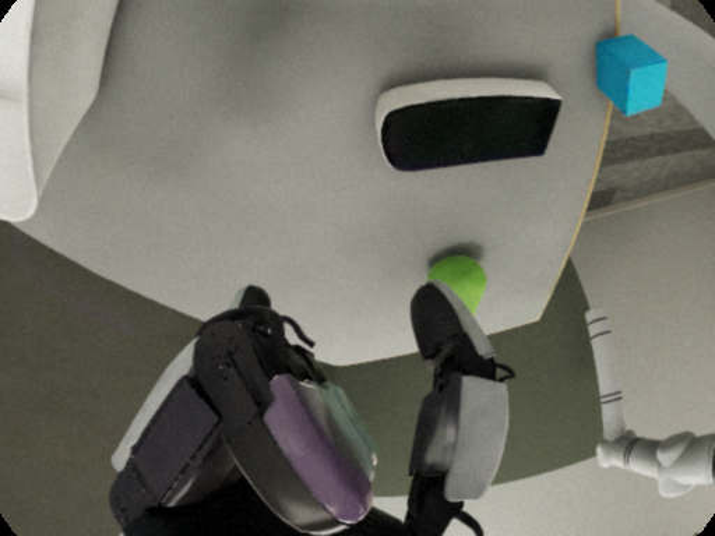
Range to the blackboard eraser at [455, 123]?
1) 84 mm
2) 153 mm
2
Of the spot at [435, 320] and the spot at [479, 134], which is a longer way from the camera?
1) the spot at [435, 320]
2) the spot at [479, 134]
2
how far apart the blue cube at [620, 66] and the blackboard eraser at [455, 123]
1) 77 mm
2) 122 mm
2
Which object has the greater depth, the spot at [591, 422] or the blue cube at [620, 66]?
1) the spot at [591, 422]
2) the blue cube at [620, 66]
1
